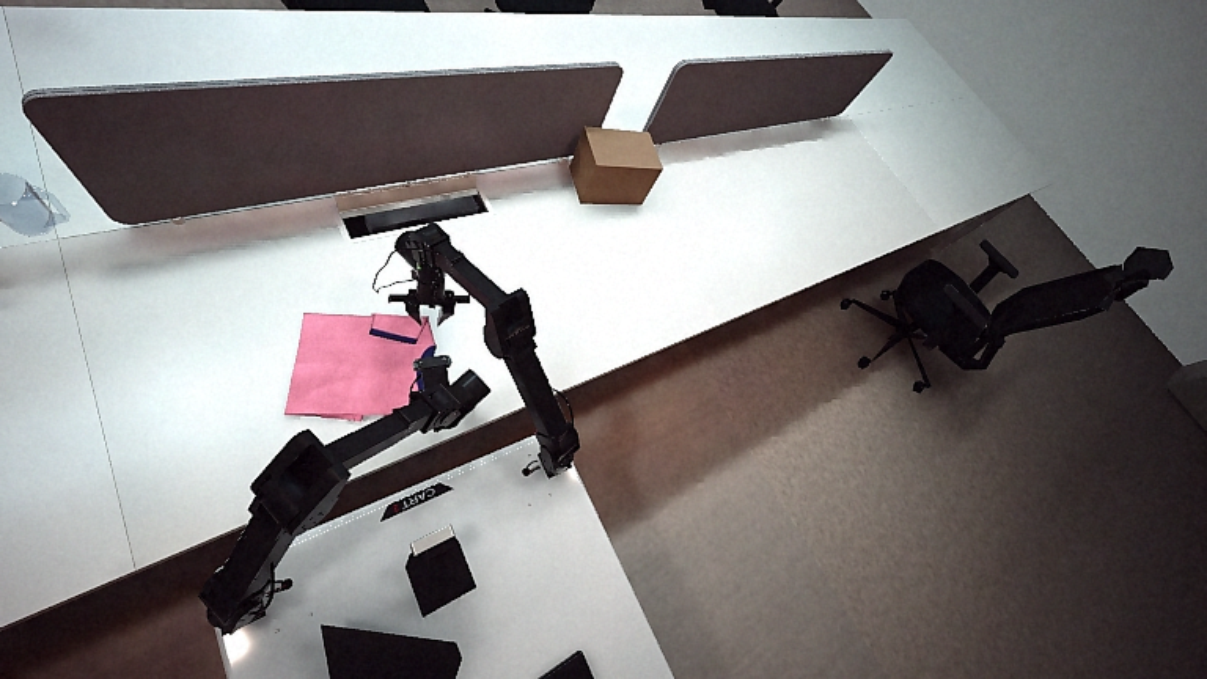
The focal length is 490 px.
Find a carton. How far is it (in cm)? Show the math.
Position in the image: (613, 156)
Edges: (570, 163), (661, 172)
Size in pixels = sqrt((661 - 570)^2 + (172 - 163)^2) = 91 px
True size ≈ 28.7 cm
Distance = focal length * true size / size in pixels = 490 * 28.7 / 91 = 154.5 cm
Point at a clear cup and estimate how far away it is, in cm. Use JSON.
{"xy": [21, 219], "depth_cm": 93.2}
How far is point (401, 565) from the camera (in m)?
0.945
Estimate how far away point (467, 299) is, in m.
1.114
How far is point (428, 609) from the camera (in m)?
0.923
